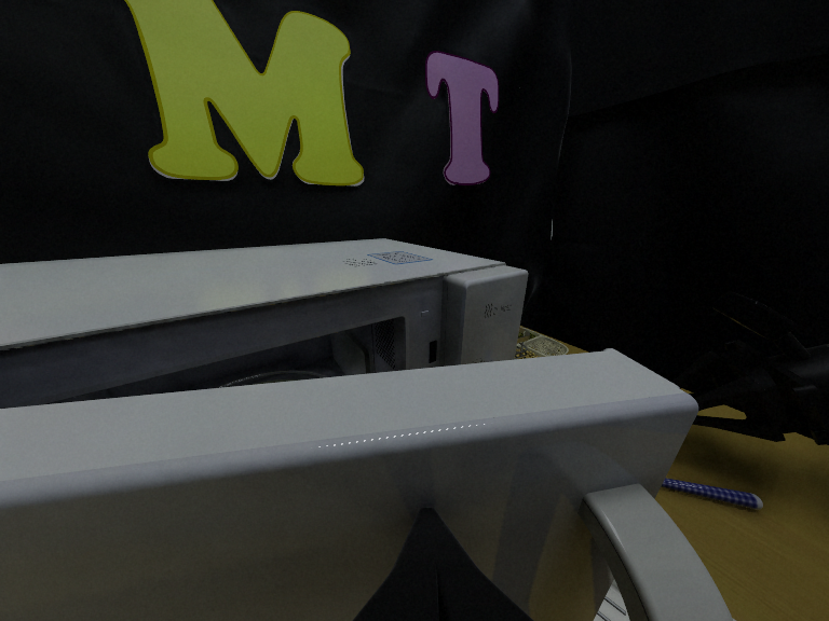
[request] Can you confirm point [722, 527] lies to the right of the end effector?
[A] Yes
[B] No
[reply] [A] Yes
[request] Estimate how much forward motion is left before the fingertips draw even with point [722, 527].
[A] 10 centimetres
[B] 20 centimetres
[reply] [B] 20 centimetres
[request] How far is point [572, 390] displaced vertically from the end effector's aim, in the end effector frame?
[A] down 4 centimetres
[B] up 4 centimetres
[reply] [B] up 4 centimetres
[request] What's the approach-axis offset to point [755, 386] from the fingertips?
[A] 18 centimetres
[B] 12 centimetres
[reply] [A] 18 centimetres
